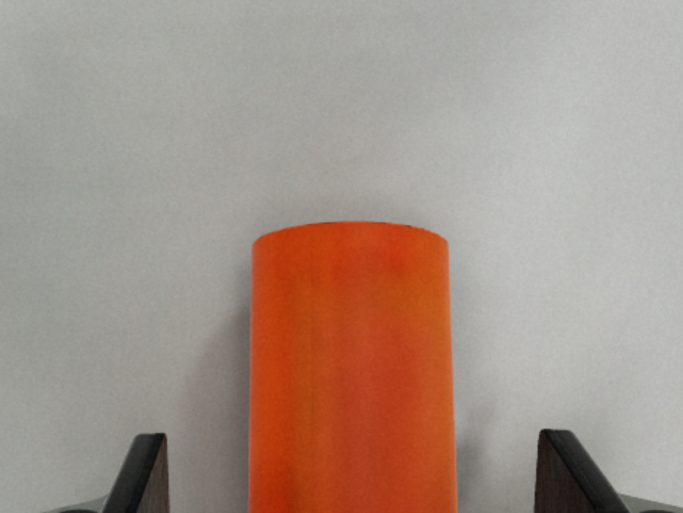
Next, the distance between the orange cylinder at pixel (348, 406) and the spot at pixel (175, 233). No need to be exact.
Measured in 3D, the distance from the orange cylinder at pixel (348, 406) to the spot at pixel (175, 233) is 8 centimeters.
Tell which is farther away: the orange cylinder at pixel (348, 406) or the spot at pixel (494, 3).
Between the spot at pixel (494, 3) and the orange cylinder at pixel (348, 406), the one that lies farther from the camera is the spot at pixel (494, 3).
Which would the camera see as farther away: the spot at pixel (263, 275) or the spot at pixel (554, 135)?
Ranking the spot at pixel (263, 275) and the spot at pixel (554, 135) by depth, the farther comes out as the spot at pixel (554, 135).
Estimate how far from the lens the spot at pixel (175, 233) is. No need to be exact.
From the lens, the spot at pixel (175, 233) is about 23 centimeters away.
Please report the distance between the lens and the spot at pixel (494, 288). No need to be exact.
Relative to the camera, the spot at pixel (494, 288) sits at a depth of 24 centimeters.
what is distance of the spot at pixel (365, 433) to the camera
No need to be exact.
The camera depth at the spot at pixel (365, 433) is 18 centimeters.
Distance from camera to the spot at pixel (520, 3): does it exceed 30 centimeters? Answer yes or no.
no
